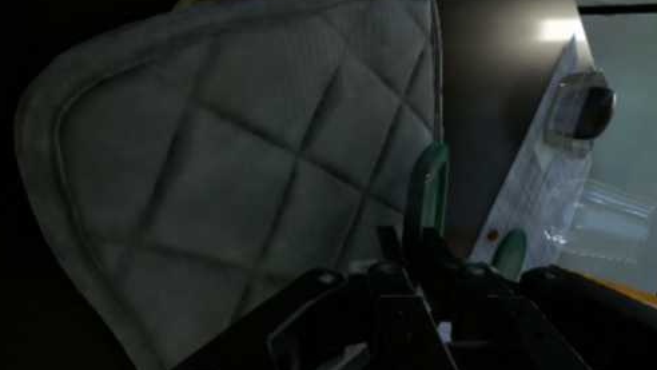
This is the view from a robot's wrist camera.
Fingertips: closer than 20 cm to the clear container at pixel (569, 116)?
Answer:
No.
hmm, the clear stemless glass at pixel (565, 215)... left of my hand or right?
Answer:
The clear stemless glass at pixel (565, 215)? right.
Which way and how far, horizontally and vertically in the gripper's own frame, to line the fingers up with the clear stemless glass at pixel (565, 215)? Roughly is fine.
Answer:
It's 23 cm right and 9 cm down.
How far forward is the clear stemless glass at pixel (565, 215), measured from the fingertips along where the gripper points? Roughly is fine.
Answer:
27 cm more.
